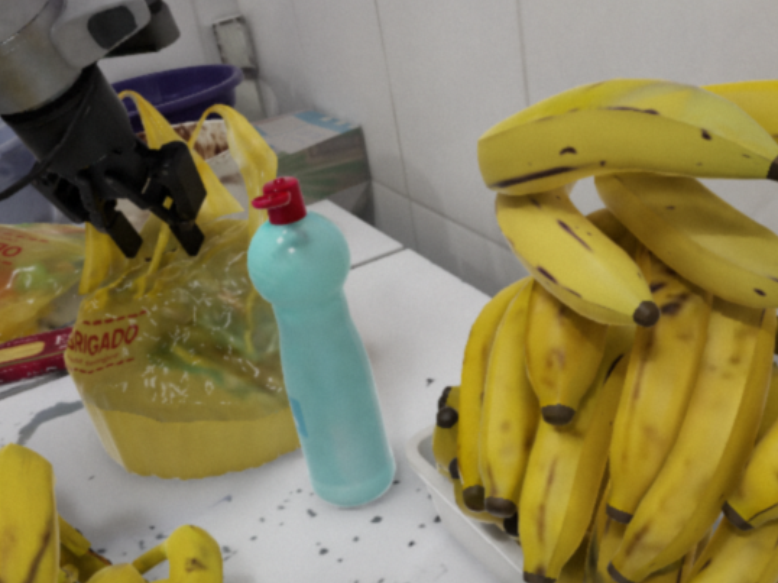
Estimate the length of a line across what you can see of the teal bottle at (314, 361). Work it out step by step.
Real size ≈ 5.6 cm
Opposite edges: (282, 369), (365, 350)
Size in pixels = √((365 - 282)² + (369 - 350)²) = 85 px
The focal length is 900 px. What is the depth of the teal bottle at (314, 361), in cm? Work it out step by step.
Depth = focal length · real size / size in pixels = 900 · 5.6 / 85 = 59.3 cm
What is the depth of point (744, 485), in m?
0.351
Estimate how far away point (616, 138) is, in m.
0.329
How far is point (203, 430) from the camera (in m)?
0.676
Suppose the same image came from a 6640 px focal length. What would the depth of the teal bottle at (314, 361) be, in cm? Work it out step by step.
Depth = focal length · real size / size in pixels = 6640 · 5.6 / 85 = 437.5 cm
